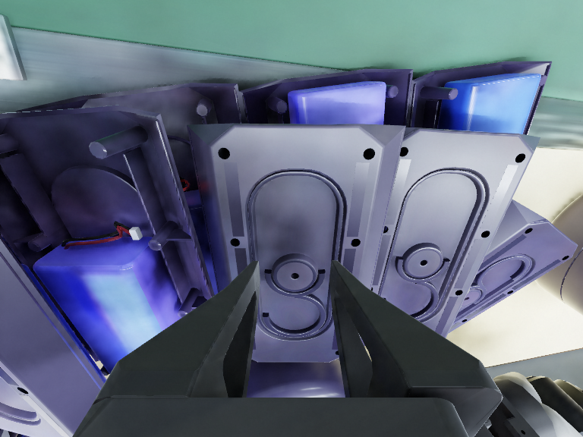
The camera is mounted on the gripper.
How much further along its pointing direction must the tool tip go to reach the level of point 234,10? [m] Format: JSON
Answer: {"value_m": 0.078}
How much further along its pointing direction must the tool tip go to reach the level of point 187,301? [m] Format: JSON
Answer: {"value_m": 0.011}
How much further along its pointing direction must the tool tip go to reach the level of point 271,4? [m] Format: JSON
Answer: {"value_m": 0.083}
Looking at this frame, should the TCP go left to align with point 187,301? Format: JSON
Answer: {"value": true}
